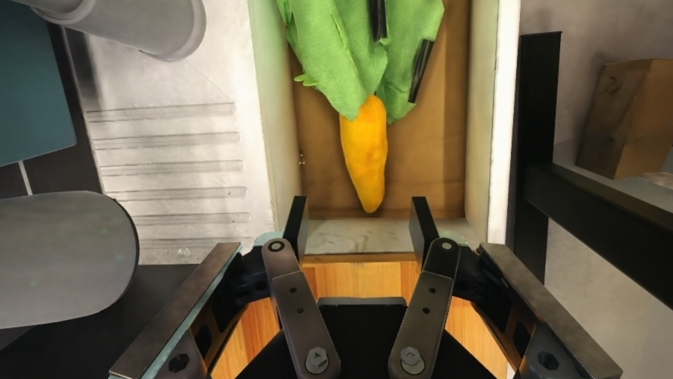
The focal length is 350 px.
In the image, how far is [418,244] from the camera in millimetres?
162

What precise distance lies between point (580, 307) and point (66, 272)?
3.425ft

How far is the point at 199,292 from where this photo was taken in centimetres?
12.1

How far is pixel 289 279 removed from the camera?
0.123 m

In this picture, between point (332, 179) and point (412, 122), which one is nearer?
point (412, 122)

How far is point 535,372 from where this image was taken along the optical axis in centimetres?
9.5

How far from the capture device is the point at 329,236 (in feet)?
0.940

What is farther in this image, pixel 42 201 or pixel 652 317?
pixel 652 317

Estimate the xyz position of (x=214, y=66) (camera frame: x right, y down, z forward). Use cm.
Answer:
(-7.4, -7.6, 21.9)

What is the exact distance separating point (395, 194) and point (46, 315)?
25.7 centimetres

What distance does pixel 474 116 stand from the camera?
26.2 cm

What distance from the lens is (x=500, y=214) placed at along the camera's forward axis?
23.5cm

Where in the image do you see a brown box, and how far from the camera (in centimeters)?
(643, 138), 59.5 centimeters

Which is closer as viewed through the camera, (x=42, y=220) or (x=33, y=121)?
(x=42, y=220)

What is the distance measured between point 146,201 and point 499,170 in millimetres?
241

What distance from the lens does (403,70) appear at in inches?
11.04

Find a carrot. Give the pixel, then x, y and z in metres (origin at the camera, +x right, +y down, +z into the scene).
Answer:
(367,126), at (0.023, -0.046, 0.256)

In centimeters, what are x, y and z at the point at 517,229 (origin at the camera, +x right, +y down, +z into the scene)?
(40.4, 8.9, 76.3)

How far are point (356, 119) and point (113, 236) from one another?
0.183m
